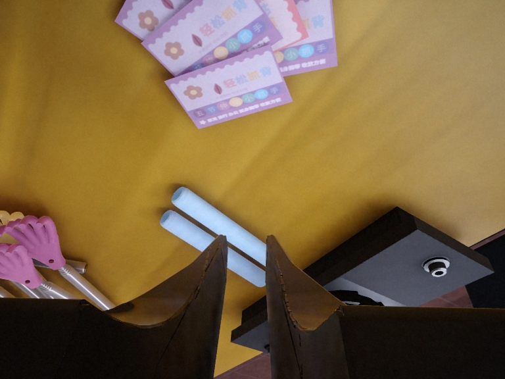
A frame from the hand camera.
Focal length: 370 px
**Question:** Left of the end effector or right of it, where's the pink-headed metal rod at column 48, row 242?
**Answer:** left

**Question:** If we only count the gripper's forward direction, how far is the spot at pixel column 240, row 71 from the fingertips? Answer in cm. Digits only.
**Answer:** 6.9

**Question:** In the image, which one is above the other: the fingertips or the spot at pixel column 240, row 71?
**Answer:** The spot at pixel column 240, row 71

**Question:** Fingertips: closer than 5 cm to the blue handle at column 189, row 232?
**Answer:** No

